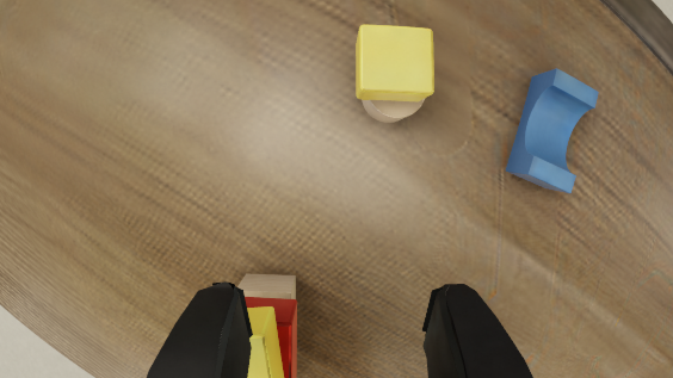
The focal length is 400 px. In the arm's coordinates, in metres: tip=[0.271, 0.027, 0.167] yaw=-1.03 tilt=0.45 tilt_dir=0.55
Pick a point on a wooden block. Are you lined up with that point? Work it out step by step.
Wooden block: pixel (267, 282)
Spot straight below the gripper: (335, 230)
Error right in the picture ≈ -0.037 m
Error up in the picture ≈ -0.026 m
Picture right, in the arm's axes = (cos(yaw), sin(yaw)) = (cos(-1.03), sin(-1.03)) = (0.515, -0.857)
Picture up, in the arm's axes = (-sin(yaw), cos(yaw)) = (0.857, 0.515)
Move = error right × picture right + error up × picture up = -0.037 × (0.515, -0.857) + (-0.026) × (0.857, 0.515) = (-0.041, 0.018) m
Goal = tip + move = (0.271, 0.027) + (-0.041, 0.018) = (0.230, 0.045) m
Length of the move = √((-0.041)² + 0.018²) = 0.045 m
Lined up (within 0.02 m)? 0.045 ≥ 0.02, so no
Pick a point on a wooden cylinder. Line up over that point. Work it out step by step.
Wooden cylinder: pixel (389, 109)
Spot straight below the gripper: (335, 230)
Error right in the picture ≈ 0.025 m
Error up in the picture ≈ 0.063 m
Picture right, in the arm's axes = (cos(yaw), sin(yaw)) = (cos(-1.03), sin(-1.03)) = (0.515, -0.857)
Picture up, in the arm's axes = (-sin(yaw), cos(yaw)) = (0.857, 0.515)
Move = error right × picture right + error up × picture up = 0.025 × (0.515, -0.857) + 0.063 × (0.857, 0.515) = (0.067, 0.011) m
Goal = tip + move = (0.271, 0.027) + (0.067, 0.011) = (0.338, 0.038) m
Length of the move = √(0.067² + 0.011²) = 0.068 m
Lined up to begin with (within 0.02 m)? 0.068 ≥ 0.02, so no
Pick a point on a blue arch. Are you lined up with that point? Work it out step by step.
Blue arch: pixel (563, 105)
Spot straight below the gripper: (335, 230)
Error right in the picture ≈ 0.126 m
Error up in the picture ≈ 0.075 m
Picture right, in the arm's axes = (cos(yaw), sin(yaw)) = (cos(-1.03), sin(-1.03)) = (0.515, -0.857)
Picture up, in the arm's axes = (-sin(yaw), cos(yaw)) = (0.857, 0.515)
Move = error right × picture right + error up × picture up = 0.126 × (0.515, -0.857) + 0.075 × (0.857, 0.515) = (0.129, -0.069) m
Goal = tip + move = (0.271, 0.027) + (0.129, -0.069) = (0.400, -0.042) m
Length of the move = √(0.129² + (-0.069)²) = 0.146 m
Lined up (within 0.02 m)? 0.146 ≥ 0.02, so no
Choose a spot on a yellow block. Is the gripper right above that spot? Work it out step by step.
Yellow block: pixel (399, 60)
Spot straight below the gripper: (335, 230)
Error right in the picture ≈ 0.025 m
Error up in the picture ≈ 0.081 m
Picture right, in the arm's axes = (cos(yaw), sin(yaw)) = (cos(-1.03), sin(-1.03)) = (0.515, -0.857)
Picture up, in the arm's axes = (-sin(yaw), cos(yaw)) = (0.857, 0.515)
Move = error right × picture right + error up × picture up = 0.025 × (0.515, -0.857) + 0.081 × (0.857, 0.515) = (0.082, 0.020) m
Goal = tip + move = (0.271, 0.027) + (0.082, 0.020) = (0.353, 0.047) m
Length of the move = √(0.082² + 0.020²) = 0.084 m
Lined up (within 0.02 m)? 0.084 ≥ 0.02, so no
